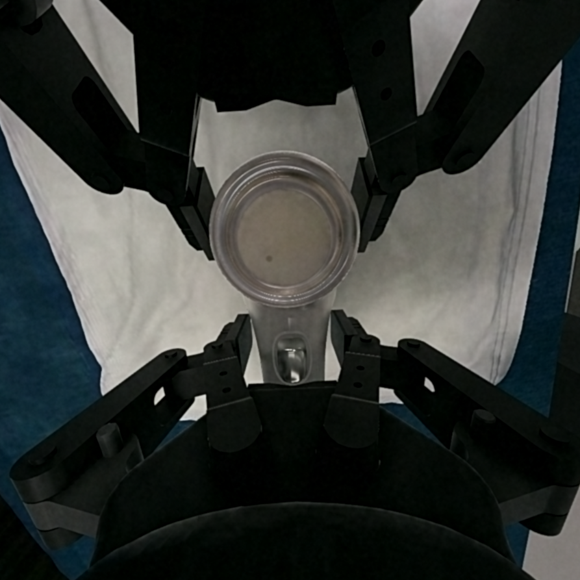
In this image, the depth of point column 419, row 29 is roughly 0.166m.
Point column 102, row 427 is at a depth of 0.068m.
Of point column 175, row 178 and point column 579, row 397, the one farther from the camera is point column 579, row 397.
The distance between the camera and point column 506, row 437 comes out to 0.064m.
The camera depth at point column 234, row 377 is 0.079m.
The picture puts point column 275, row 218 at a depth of 0.079m.
